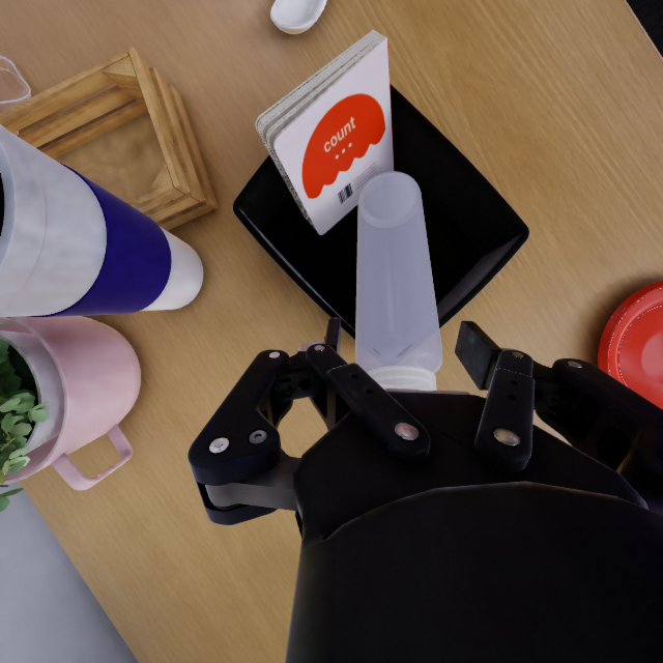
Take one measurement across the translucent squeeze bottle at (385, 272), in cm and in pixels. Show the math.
Physical span ≈ 4.8 cm
Edge pixels: (356, 272), (431, 272)
Span in pixels = 431 - 356 = 75 px
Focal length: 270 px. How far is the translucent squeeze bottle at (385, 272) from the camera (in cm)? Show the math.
Depth = focal length × physical span / span in pixels = 270 × 4.8 / 75 = 17.3 cm
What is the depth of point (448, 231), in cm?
24.4
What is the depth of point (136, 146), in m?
0.256
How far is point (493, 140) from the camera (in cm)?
24.2
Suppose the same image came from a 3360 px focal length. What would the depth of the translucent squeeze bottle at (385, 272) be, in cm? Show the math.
Depth = focal length × physical span / span in pixels = 3360 × 4.8 / 75 = 215.0 cm
